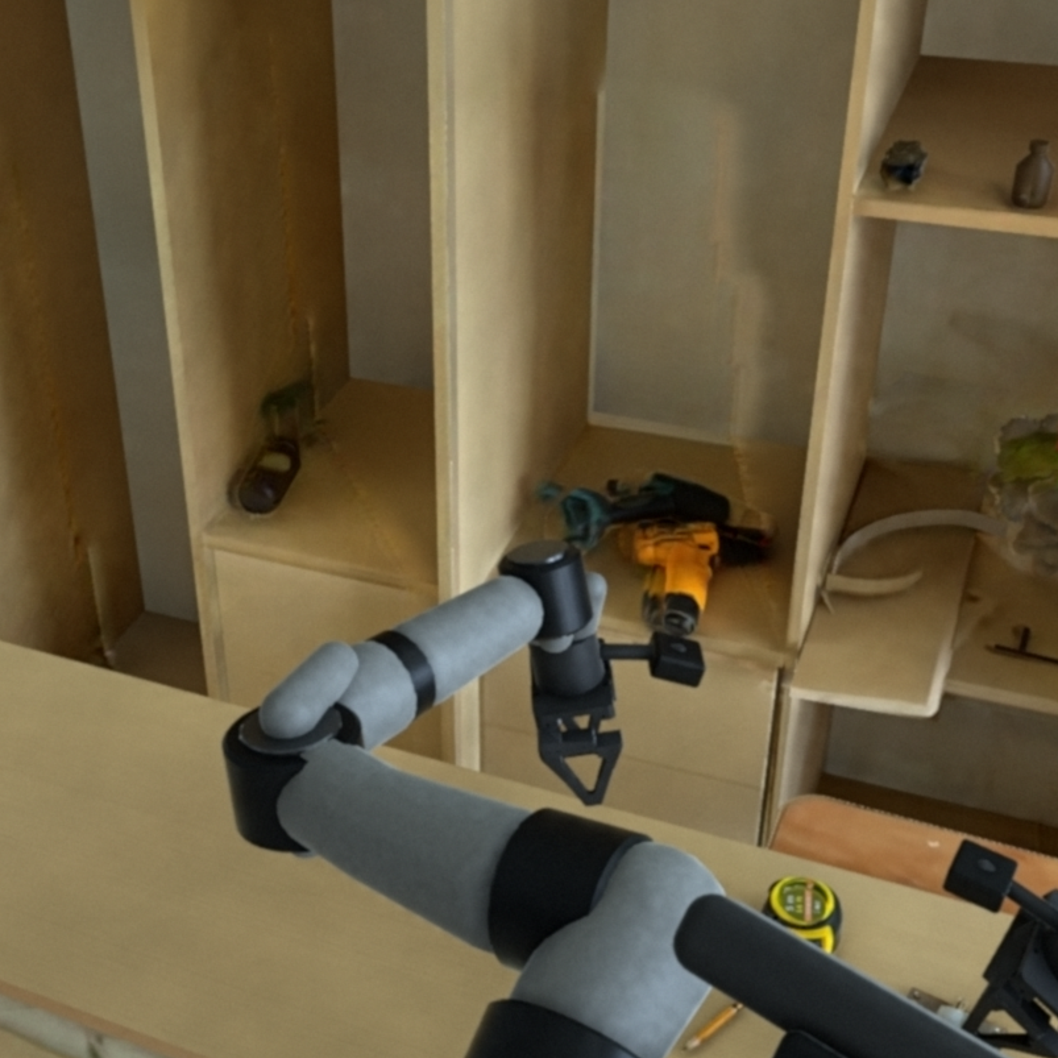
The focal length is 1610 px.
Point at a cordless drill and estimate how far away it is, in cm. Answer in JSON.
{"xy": [659, 489], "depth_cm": 205.5}
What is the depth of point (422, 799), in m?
0.902
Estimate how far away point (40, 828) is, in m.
1.506
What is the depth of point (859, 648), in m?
1.812
